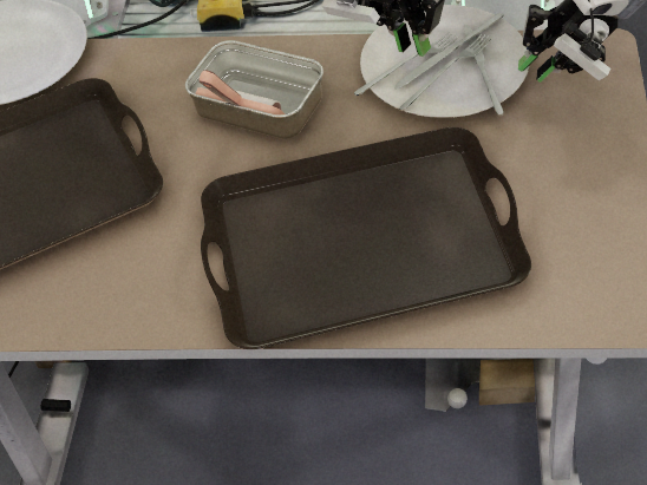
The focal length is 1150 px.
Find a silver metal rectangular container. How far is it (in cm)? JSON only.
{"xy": [260, 69], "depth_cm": 176.9}
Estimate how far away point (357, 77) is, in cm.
177.6
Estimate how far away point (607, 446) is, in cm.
229.0
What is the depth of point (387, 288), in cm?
147.6
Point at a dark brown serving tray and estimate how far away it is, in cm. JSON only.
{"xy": [279, 259], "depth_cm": 151.6}
